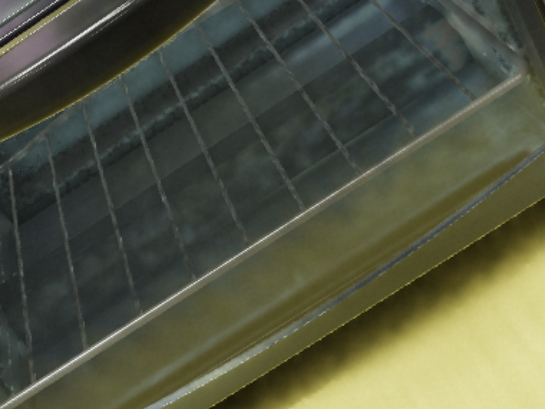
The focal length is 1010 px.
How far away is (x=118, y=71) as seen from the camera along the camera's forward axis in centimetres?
30.0

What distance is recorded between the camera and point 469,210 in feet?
1.33

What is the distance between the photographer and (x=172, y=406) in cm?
41.6

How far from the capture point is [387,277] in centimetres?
41.1

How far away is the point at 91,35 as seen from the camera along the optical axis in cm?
29.2

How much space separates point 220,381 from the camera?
415 mm

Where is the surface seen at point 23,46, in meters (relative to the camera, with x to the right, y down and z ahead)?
(-0.077, -0.049, 0.307)

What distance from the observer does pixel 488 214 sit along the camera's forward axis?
1.341ft

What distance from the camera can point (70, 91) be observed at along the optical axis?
0.30 meters

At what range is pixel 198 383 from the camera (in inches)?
16.36

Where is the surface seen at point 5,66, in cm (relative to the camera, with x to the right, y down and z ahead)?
(-8.2, -4.2, 30.5)

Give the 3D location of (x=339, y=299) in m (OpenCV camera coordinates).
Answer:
(0.027, 0.039, 0.412)
